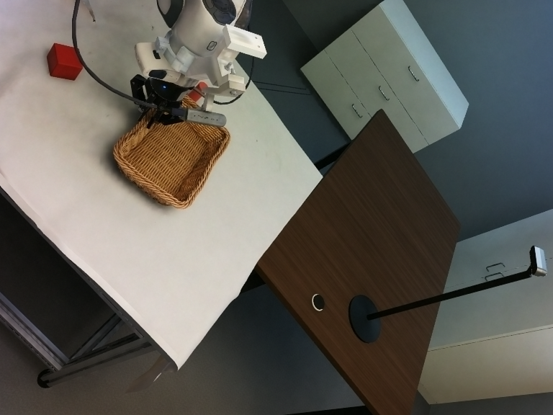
Query: what is distance of the spot at column 65, row 110 to the camera
Result: 37.6 inches
Query: What's the spatial distance between the red cube @ column 67, row 60 and the spot at column 37, row 145?
Result: 7.7 inches
Query: If you stretched a string from the spot at column 341, row 308 straight to the spot at column 109, row 190, how long would it be?
Result: 29.6 inches
Query: What is the distance between the spot at column 19, row 388 and the spot at column 89, row 359, measured point to point?
Result: 16.0 inches
Query: distance the spot at column 105, row 216 and the spot at column 65, row 110
Result: 9.5 inches
